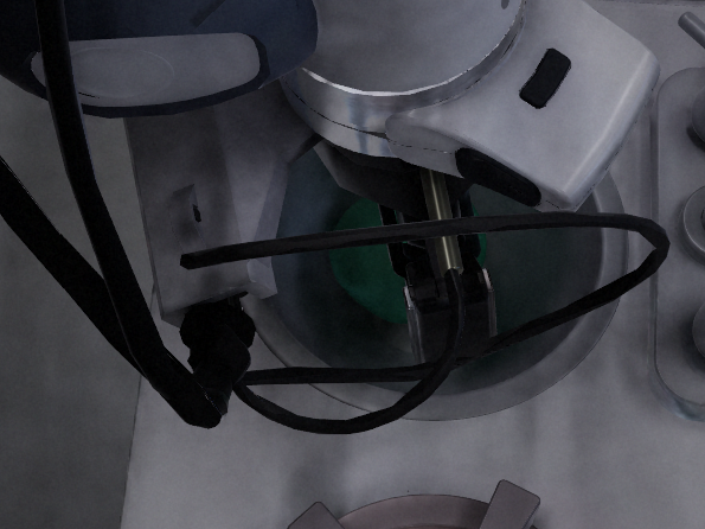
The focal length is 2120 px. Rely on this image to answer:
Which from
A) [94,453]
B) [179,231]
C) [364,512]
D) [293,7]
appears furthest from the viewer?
[94,453]

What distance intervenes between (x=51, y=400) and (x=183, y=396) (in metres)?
0.671

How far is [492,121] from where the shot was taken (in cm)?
68.7

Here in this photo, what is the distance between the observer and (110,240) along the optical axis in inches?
23.76

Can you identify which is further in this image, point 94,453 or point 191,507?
point 94,453

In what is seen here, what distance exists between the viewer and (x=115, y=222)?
136.8cm

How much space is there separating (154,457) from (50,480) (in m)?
0.473

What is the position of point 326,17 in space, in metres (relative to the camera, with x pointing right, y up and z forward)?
(-0.008, 0.074, 0.637)

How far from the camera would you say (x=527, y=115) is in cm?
68.9

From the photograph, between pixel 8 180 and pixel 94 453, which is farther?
pixel 94 453

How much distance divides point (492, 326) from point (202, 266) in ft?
0.537

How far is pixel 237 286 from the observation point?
70.3cm

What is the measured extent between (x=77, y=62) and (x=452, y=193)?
188mm

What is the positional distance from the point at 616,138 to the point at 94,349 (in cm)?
68.6

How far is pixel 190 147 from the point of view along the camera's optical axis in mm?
726

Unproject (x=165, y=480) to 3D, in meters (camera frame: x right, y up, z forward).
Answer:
(-0.073, -0.084, 0.825)

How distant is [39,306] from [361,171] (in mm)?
624

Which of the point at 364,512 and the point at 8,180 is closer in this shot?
the point at 8,180

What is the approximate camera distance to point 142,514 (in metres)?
0.819

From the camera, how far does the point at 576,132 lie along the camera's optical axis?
69.0cm

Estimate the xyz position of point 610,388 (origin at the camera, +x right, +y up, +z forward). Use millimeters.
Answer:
(103, -49, 844)

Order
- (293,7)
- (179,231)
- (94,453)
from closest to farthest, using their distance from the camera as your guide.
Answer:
(293,7) → (179,231) → (94,453)

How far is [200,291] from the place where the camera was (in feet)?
2.319
